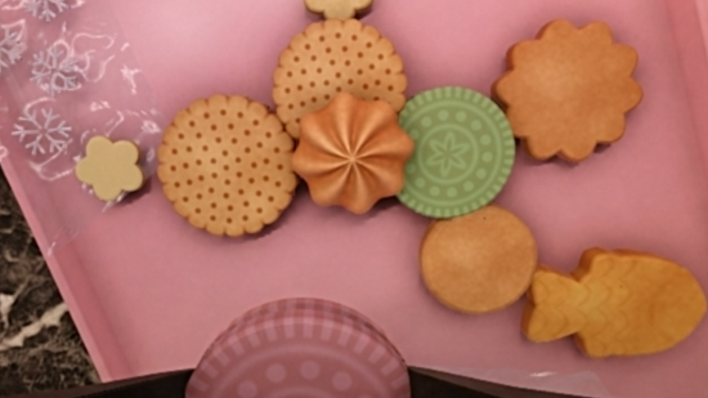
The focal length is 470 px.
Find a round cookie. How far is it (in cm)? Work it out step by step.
Location: (205, 141)
Opposite edges: (183, 109), (272, 221)
Size in the image = sqrt((272 - 183)**2 + (221 - 109)**2) = 143 px
Real size ~ 4.5 cm
Distance from the camera = focal length * real size / size in the image = 470 * 4.5 / 143 = 14.8 cm
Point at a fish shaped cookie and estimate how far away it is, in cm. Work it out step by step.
Location: (654, 290)
Opposite edges: (527, 296), (706, 310)
Size in the image = sqrt((706 - 527)**2 + (310 - 296)**2) = 180 px
Real size ~ 5.5 cm
Distance from the camera = focal length * real size / size in the image = 470 * 5.5 / 180 = 14.4 cm
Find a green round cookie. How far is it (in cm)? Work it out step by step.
Location: (446, 164)
Opposite edges: (453, 217), (458, 86)
Size in the image = sqrt((458 - 453)**2 + (217 - 86)**2) = 131 px
Real size ~ 4.0 cm
Distance from the camera = focal length * real size / size in the image = 470 * 4.0 / 131 = 14.4 cm
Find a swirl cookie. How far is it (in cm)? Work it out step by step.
Location: (361, 134)
Opposite edges: (341, 205), (364, 100)
Size in the image = sqrt((364 - 341)**2 + (205 - 100)**2) = 107 px
Real size ~ 3.2 cm
Distance from the camera = focal length * real size / size in the image = 470 * 3.2 / 107 = 14.1 cm
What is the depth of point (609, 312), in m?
0.153
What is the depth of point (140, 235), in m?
0.169
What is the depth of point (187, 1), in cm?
15.3
